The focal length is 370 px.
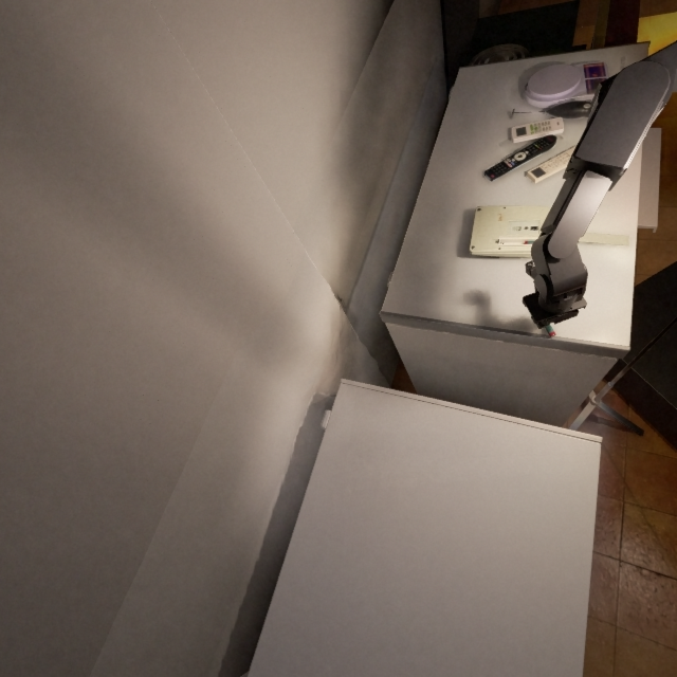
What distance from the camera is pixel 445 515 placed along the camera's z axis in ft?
2.577

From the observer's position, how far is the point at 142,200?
1.586ft

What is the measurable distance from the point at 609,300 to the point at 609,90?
44.1cm

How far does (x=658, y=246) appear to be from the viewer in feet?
5.569

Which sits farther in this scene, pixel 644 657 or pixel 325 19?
pixel 644 657

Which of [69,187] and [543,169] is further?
[543,169]

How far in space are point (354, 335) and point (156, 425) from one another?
0.664 meters

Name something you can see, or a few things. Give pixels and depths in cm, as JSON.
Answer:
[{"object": "slender pole", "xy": [632, 426], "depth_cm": 139.3}, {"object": "black tv remote", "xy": [548, 142], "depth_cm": 106.9}, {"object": "white remote", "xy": [515, 134], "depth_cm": 113.3}, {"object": "battery cover", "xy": [605, 237], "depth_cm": 91.1}]

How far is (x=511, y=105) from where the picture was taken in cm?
121.6

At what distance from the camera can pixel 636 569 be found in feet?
4.124

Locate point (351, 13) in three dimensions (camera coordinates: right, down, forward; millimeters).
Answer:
(34, -825, 941)

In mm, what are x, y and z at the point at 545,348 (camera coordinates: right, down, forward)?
(507, 25, 911)

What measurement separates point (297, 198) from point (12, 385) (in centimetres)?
63.6

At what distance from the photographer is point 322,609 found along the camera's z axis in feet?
2.582

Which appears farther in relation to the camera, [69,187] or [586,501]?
[586,501]

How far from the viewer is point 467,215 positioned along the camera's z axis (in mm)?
1082

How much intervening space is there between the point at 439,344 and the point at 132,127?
0.886 metres

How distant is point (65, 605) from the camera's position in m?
0.513
